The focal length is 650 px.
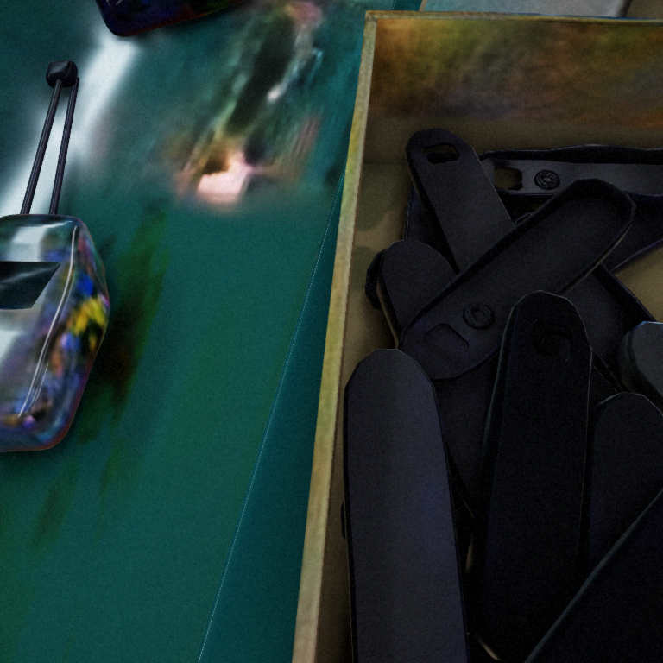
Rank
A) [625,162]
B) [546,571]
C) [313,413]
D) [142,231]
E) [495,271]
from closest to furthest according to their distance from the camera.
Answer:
1. [546,571]
2. [495,271]
3. [313,413]
4. [625,162]
5. [142,231]

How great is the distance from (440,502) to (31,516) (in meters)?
0.15

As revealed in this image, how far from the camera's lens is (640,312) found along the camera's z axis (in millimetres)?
236

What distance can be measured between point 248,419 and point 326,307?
0.06 meters

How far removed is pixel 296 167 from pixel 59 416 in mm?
160

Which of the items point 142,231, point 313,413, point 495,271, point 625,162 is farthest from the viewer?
point 142,231

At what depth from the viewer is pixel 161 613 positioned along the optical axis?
21.7 centimetres

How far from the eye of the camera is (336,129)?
331mm

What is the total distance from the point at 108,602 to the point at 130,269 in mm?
138

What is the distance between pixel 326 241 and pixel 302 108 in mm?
94

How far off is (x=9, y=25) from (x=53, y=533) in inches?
12.04

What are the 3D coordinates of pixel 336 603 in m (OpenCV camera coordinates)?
(0.001, 0.084, 0.202)

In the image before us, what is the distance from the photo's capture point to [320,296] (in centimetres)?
27.1

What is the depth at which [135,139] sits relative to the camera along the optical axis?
331 mm

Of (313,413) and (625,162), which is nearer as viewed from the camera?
(313,413)

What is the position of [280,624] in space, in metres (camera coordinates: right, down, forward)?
(-0.016, 0.093, 0.208)

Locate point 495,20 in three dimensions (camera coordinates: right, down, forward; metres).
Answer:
(0.059, -0.111, 0.233)

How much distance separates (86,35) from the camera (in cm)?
37.5

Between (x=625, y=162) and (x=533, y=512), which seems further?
(x=625, y=162)

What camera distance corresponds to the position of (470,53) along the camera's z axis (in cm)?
24.5

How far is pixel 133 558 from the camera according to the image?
0.741 ft

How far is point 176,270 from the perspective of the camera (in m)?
0.29

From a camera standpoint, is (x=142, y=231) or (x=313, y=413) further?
(x=142, y=231)
